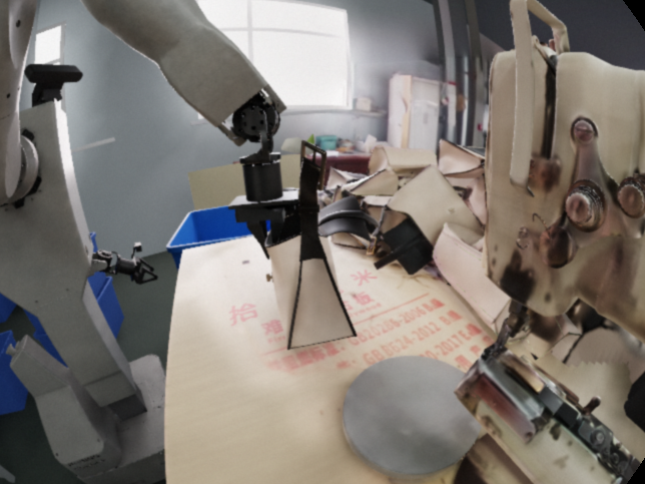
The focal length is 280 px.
<question>the depth at the beige bag at (364, 186)? Use inches.</question>
<answer>The beige bag at (364, 186) lies at roughly 34.6 in from the camera.</answer>
<question>Give me the direct distance from pixel (531, 290) to the grey round disc at (411, 400). Use inches.</question>
<answer>The direct distance between pixel (531, 290) and the grey round disc at (411, 400) works out to 9.0 in.</answer>
<question>2 in: is the sewing machine at (559, 110) farther than that from the camera?</question>
<answer>yes</answer>
<question>What distance separates the grey round disc at (411, 400) from the camera? Use inches.</question>
<answer>The z-distance from the camera to the grey round disc at (411, 400) is 11.8 in.</answer>
